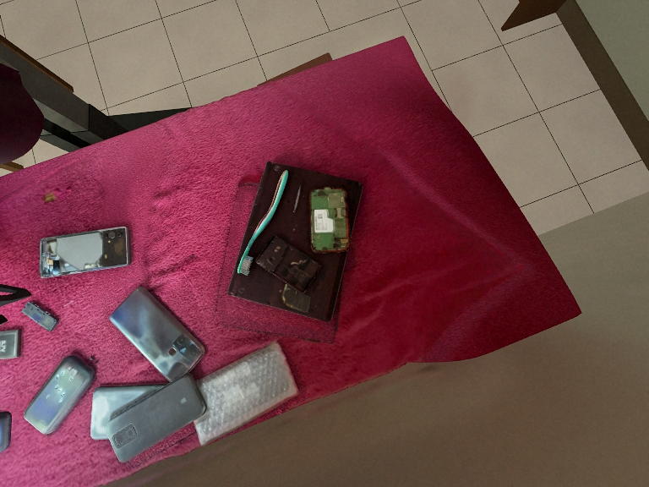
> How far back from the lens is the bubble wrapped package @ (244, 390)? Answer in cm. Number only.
35.9
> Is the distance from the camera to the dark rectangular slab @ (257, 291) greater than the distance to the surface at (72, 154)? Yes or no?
no
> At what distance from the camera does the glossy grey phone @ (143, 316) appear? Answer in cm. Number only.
37.8
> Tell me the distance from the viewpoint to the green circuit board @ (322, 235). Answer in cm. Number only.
36.2
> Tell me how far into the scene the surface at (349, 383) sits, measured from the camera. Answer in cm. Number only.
37.3
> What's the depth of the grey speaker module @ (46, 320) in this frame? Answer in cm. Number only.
38.2
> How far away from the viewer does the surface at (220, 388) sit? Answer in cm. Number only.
36.2
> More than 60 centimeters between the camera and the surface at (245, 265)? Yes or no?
no
